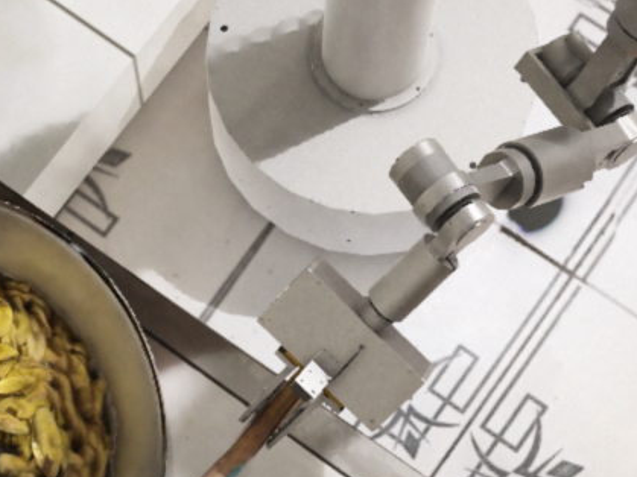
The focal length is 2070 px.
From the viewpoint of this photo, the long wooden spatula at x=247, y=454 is 7 feet away.
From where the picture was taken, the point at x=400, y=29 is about 9 feet away.
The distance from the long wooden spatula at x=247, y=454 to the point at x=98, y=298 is 1 foot.
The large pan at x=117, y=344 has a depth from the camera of 7 feet.
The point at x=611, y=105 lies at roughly 7 feet from the camera.
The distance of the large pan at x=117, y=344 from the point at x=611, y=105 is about 2 feet.
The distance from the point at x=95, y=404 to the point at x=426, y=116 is 3 feet.
